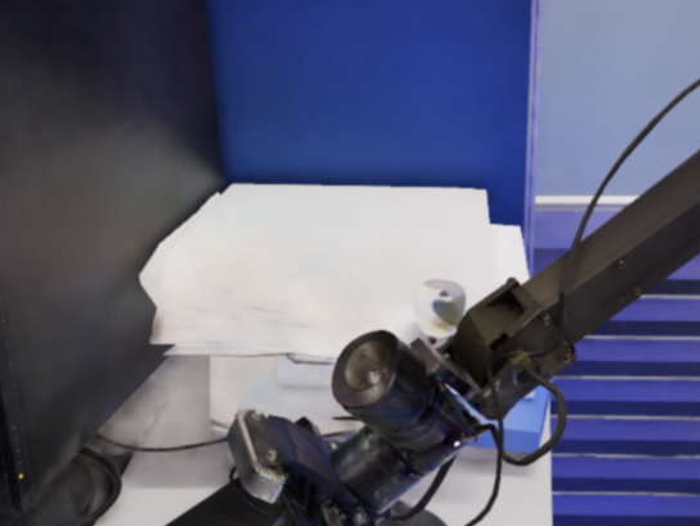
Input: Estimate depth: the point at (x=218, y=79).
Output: About 247 cm from the camera.
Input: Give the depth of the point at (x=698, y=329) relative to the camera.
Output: 269 cm from the camera.
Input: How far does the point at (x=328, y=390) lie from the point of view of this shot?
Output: Looks like 241 cm.
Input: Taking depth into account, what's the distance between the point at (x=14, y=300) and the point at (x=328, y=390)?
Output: 31 cm
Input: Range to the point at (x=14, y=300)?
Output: 224 cm or so.
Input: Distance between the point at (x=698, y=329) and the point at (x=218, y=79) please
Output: That's roughly 55 cm.
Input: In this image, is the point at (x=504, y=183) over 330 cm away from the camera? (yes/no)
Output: no
